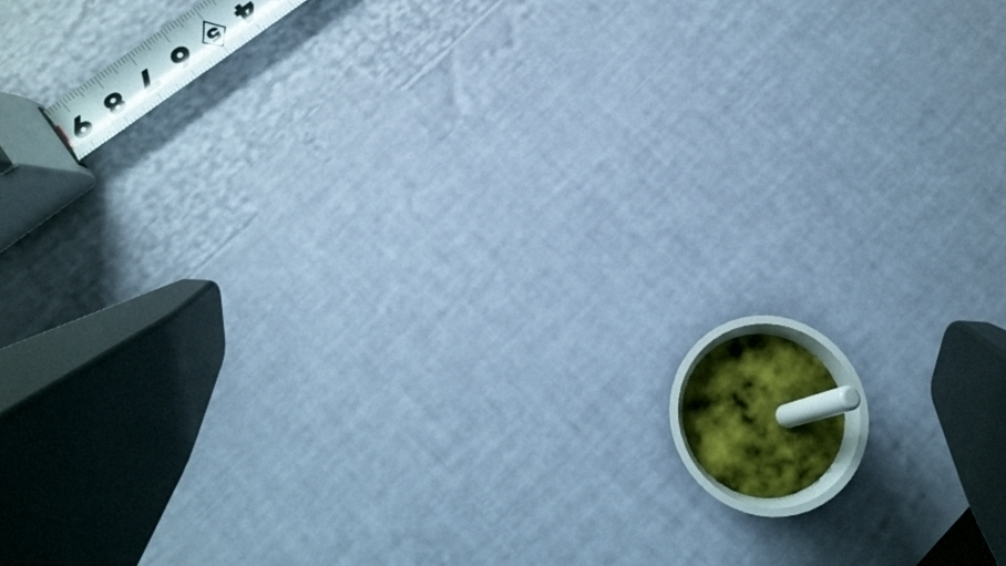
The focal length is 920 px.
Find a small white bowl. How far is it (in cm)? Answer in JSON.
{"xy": [765, 403], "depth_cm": 19.5}
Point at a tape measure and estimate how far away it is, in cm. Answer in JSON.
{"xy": [11, 142], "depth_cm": 20.4}
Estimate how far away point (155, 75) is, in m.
0.229
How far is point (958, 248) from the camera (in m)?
0.221
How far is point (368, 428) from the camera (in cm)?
21.4
